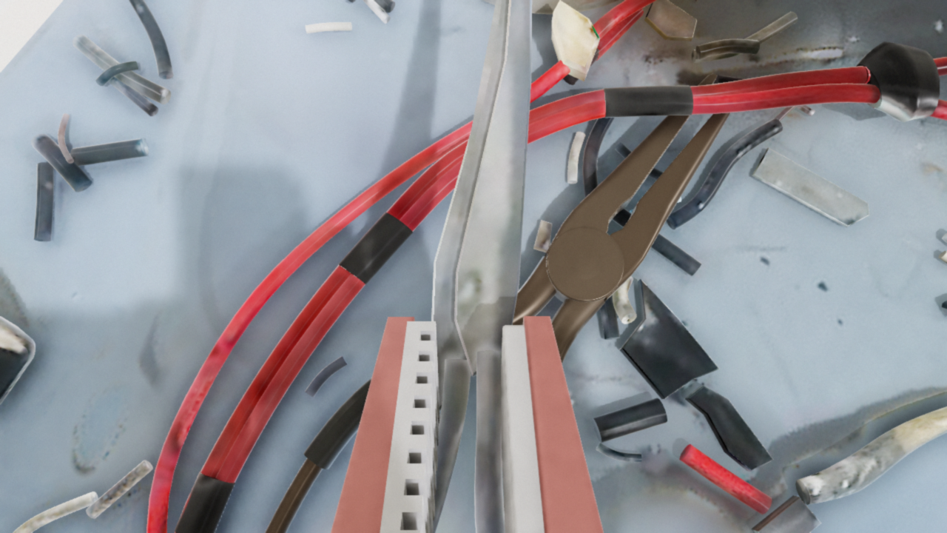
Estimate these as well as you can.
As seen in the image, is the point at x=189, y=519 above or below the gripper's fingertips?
Below
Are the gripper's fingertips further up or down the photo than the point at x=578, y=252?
Down
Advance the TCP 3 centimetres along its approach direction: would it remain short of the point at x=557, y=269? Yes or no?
Yes
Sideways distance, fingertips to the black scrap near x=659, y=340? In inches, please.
1.8 inches right
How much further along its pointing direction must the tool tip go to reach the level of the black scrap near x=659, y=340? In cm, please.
4.3 centimetres
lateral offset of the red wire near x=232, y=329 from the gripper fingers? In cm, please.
5.7 centimetres left
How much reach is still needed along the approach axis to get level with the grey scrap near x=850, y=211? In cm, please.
6.9 centimetres
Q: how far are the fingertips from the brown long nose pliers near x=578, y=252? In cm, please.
6.0 centimetres
